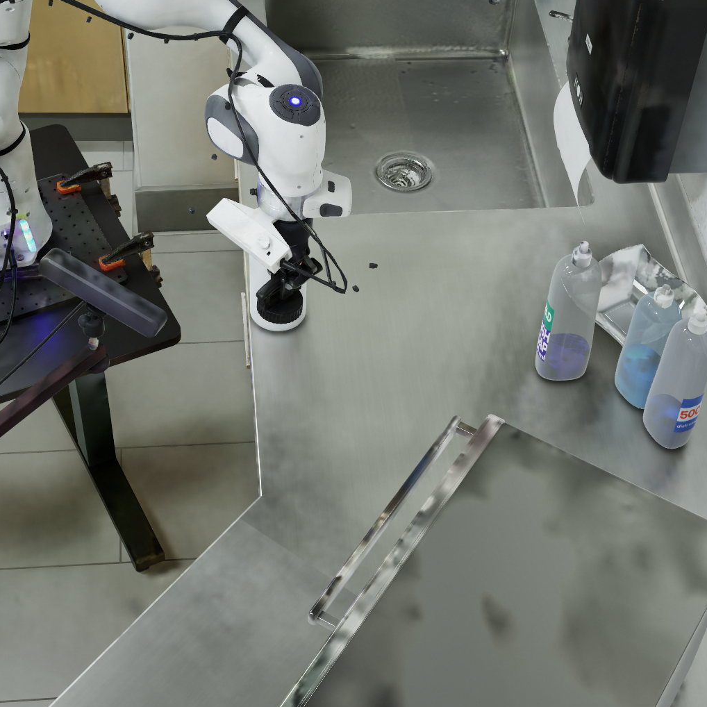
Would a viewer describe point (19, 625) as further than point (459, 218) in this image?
Yes

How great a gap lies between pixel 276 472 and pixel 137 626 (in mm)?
322

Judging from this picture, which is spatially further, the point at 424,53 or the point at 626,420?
the point at 424,53

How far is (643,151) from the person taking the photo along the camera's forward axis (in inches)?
89.79

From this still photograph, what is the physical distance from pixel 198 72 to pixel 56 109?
57.3cm

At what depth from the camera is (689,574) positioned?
172.8 centimetres

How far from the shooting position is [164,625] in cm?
202.6

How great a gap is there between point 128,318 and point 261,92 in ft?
1.14

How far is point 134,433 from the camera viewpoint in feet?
10.94

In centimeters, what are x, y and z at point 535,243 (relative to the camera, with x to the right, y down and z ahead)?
(31.2, -18.9, 255.7)

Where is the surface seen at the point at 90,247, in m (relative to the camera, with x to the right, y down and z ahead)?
(-0.467, -0.188, 2.645)

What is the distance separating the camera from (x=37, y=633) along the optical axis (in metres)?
2.98

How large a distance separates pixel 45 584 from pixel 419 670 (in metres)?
1.60

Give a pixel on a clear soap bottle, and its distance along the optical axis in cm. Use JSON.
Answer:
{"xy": [580, 289], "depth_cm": 220.2}

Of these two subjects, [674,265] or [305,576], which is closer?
[305,576]

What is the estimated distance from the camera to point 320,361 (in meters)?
2.36

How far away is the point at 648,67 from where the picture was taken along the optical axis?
216.3 cm

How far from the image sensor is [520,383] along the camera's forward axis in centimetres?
234.3
